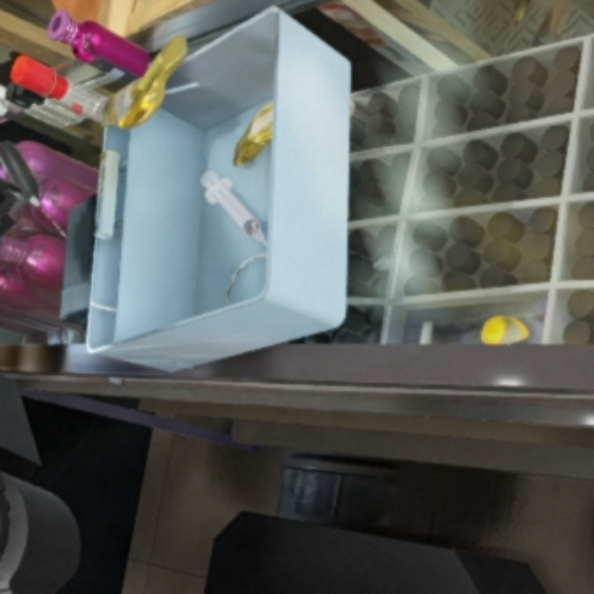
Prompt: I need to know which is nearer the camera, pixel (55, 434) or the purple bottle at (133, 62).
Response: The purple bottle at (133, 62)

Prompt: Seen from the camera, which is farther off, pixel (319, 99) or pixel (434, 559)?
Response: Pixel (434, 559)

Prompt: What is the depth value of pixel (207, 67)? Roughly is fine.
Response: 99 cm

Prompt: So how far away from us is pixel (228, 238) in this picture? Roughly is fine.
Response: 102 cm

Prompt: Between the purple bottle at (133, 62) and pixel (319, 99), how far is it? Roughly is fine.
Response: 37 cm

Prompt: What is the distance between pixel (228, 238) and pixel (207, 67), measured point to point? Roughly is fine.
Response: 16 cm

